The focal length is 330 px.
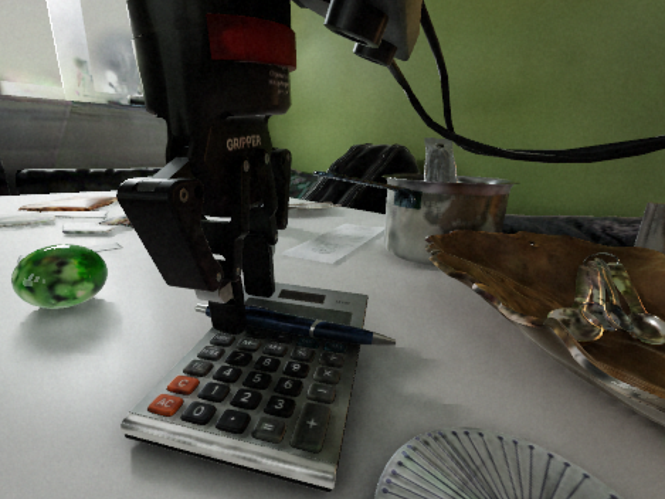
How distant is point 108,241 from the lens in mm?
478

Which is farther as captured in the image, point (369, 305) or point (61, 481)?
point (369, 305)

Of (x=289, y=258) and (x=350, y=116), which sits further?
(x=350, y=116)

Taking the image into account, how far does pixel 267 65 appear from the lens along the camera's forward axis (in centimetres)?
14.9

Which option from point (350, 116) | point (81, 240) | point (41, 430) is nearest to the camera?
point (41, 430)

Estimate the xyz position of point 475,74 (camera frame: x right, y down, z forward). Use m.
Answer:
(0.485, -0.602, 1.171)

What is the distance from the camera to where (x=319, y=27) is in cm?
164.2

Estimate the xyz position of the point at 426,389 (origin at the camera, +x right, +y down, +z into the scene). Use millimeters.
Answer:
(55, 83, 202)

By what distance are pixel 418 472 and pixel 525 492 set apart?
0.040 m

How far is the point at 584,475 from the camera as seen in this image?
0.468 feet

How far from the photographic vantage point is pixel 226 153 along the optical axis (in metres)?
0.163

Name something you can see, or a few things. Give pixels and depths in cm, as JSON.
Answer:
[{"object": "steel pot", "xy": [404, 228], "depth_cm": 43.0}, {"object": "blue pen", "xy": [326, 328], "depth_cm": 21.2}, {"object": "calculator", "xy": [263, 399], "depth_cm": 16.6}, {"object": "green ball", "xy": [64, 264], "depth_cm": 25.6}, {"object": "metal utensils", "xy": [587, 328], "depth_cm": 24.9}, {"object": "white paper sheet", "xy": [333, 240], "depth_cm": 53.2}]

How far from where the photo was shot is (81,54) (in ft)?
4.961

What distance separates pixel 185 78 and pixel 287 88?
0.049 metres

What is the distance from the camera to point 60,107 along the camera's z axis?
1444 millimetres

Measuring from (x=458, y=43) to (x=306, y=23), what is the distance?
881 mm

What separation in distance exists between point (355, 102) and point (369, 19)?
1.570m

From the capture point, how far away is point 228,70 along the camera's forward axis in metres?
0.139
